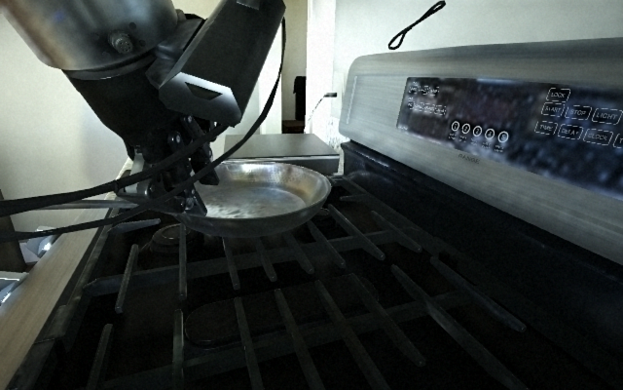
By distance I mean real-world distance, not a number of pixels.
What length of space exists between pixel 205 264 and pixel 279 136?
65.8 centimetres

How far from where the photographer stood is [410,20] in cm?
71.2

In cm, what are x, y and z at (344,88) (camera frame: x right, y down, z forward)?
(10.6, -34.5, 104.2)

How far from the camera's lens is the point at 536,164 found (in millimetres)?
317

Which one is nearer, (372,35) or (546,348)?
(546,348)

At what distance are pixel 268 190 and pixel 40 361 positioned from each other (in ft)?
1.329

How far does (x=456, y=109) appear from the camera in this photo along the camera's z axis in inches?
16.17

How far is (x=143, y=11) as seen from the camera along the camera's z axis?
0.587ft

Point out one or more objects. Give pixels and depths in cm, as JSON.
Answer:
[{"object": "grate", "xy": [432, 305], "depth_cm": 32.9}]

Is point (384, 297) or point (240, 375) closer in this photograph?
point (240, 375)

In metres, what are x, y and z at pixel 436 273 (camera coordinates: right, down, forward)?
(0.180, 0.113, 0.463)

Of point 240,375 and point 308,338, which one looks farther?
point 240,375

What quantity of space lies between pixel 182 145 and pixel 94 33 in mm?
111

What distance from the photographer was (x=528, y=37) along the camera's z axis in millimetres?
476

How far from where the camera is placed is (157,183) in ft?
0.808

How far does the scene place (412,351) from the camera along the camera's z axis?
274mm

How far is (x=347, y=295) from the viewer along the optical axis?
1.261 ft

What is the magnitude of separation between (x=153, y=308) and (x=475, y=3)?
68.9 centimetres
